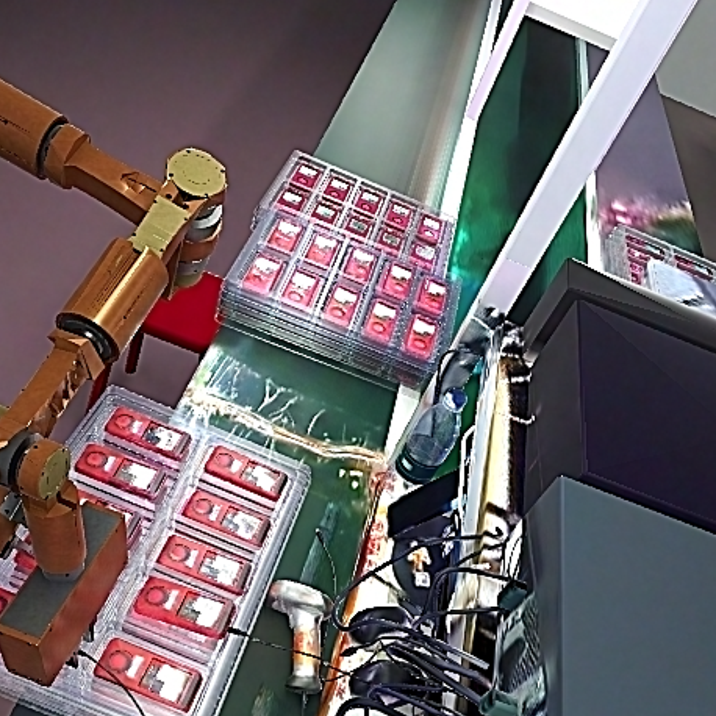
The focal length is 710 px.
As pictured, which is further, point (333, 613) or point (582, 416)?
point (582, 416)

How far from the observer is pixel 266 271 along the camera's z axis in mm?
1380

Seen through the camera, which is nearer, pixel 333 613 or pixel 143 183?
pixel 333 613

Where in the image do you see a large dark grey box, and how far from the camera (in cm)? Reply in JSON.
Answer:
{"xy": [694, 685], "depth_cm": 48.4}

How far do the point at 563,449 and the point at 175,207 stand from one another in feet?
1.408

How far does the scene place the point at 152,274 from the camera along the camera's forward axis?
0.639 metres

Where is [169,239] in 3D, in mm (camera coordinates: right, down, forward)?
(-172, -100, 673)

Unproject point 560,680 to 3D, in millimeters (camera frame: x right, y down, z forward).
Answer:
(137, 218, 453)

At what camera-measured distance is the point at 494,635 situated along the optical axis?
1.938ft

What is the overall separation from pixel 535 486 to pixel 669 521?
0.449ft

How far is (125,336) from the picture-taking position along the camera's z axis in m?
0.610

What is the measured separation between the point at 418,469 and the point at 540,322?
0.294 metres

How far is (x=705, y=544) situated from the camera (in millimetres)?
605

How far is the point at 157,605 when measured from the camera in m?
0.775

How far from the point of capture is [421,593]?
0.988 m

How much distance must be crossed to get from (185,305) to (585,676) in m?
1.513

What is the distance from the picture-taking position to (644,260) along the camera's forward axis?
2.002m
